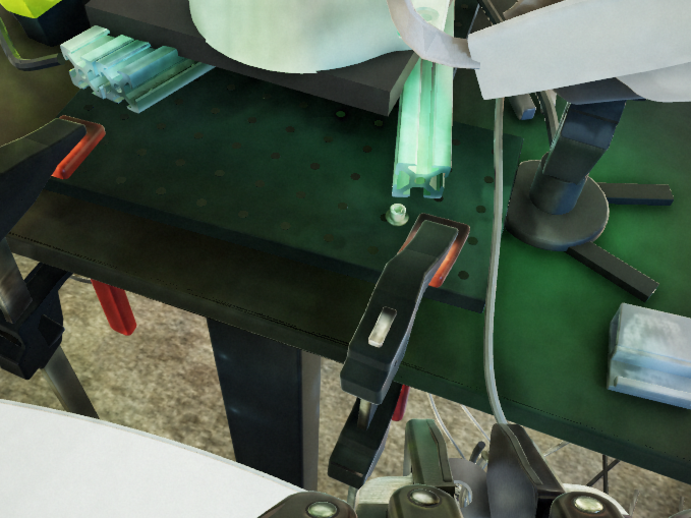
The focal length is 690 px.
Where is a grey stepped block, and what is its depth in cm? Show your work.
Pixel: (644, 354)
Edges: (645, 398), (664, 312)
Size in pixels = sqrt((664 - 645)**2 + (398 - 312)**2) = 88 px
Actual size ~ 4.6 cm
Depth = focal length * actual size / size in pixels = 690 * 4.6 / 88 = 36.1 cm
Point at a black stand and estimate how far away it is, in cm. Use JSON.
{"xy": [552, 212], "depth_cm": 40.2}
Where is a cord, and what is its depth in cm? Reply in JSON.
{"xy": [488, 307], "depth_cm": 34.4}
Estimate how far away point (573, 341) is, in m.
0.364
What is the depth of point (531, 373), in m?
0.351
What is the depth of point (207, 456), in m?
0.338
